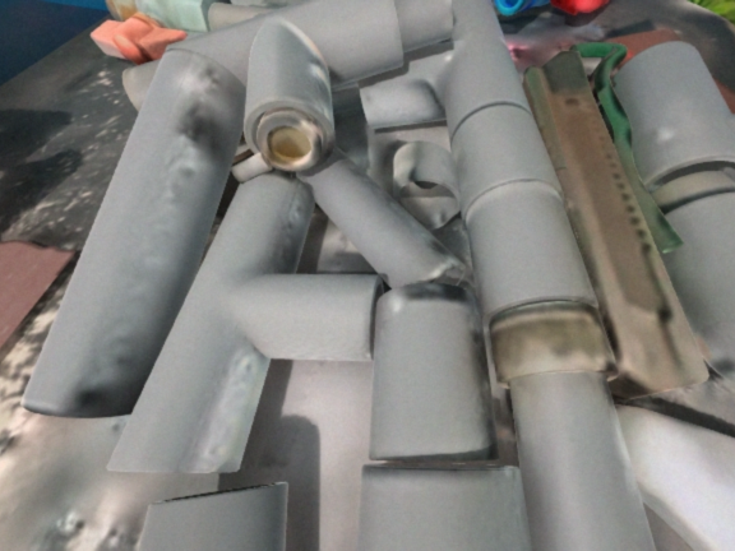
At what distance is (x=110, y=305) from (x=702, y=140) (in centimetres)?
16.3

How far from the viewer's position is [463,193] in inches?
3.60

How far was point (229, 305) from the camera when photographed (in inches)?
3.15

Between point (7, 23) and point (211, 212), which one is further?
point (7, 23)

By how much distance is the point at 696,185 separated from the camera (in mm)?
78

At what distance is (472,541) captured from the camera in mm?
44

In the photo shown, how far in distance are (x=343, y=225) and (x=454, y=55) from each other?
0.08m

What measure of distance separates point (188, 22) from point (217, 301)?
21.1 centimetres

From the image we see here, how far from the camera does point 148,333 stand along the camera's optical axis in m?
0.09

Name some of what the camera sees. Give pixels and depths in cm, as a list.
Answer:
- grey pipe tee (249,274): 8.5 cm
- long grey pipe (190,158): 9.2 cm
- grey coupling (442,407): 5.7 cm

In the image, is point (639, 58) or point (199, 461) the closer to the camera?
point (199, 461)

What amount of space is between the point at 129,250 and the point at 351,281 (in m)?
0.06

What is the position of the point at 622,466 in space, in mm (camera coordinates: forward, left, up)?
(51, -46, -34)

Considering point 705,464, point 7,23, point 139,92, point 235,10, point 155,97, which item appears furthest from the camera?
point 7,23

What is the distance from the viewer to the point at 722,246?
68 millimetres

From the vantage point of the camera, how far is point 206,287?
8.2 cm

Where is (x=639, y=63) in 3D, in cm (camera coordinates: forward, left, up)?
(10.6, -10.3, 8.0)

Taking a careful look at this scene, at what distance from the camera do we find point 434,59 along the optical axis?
118 millimetres
